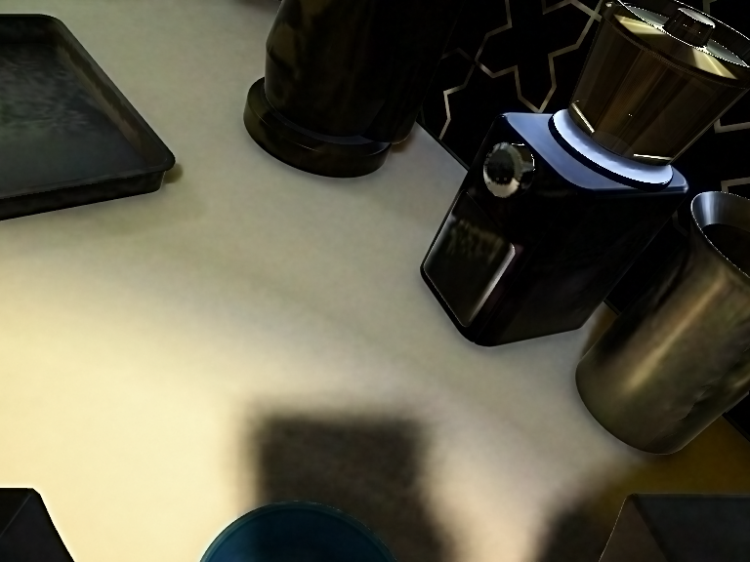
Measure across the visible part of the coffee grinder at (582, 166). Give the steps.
True size ≈ 28.7 cm
Edges: (455, 326), (706, 13)
Size in pixels = √((706 - 455)² + (326 - 13)²) = 401 px
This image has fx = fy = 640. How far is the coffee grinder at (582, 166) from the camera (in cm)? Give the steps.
Distance from the camera = focal length × true size / size in pixels = 640 × 28.7 / 401 = 45.8 cm
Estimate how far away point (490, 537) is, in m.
0.424
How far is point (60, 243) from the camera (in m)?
0.496
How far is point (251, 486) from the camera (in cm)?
39.9
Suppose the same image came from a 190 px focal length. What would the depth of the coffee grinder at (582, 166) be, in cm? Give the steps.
Distance from the camera = focal length × true size / size in pixels = 190 × 28.7 / 401 = 13.6 cm
